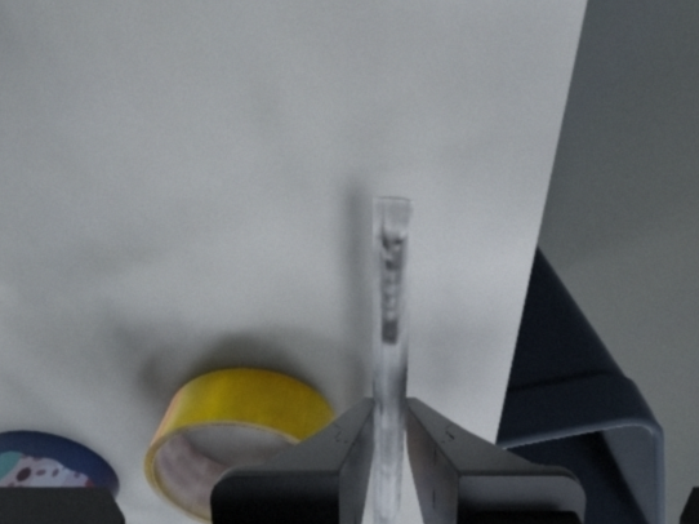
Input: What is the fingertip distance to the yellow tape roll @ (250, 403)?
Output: Close to 2.7 inches.
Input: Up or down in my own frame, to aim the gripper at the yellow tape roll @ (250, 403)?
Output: You'd move down.
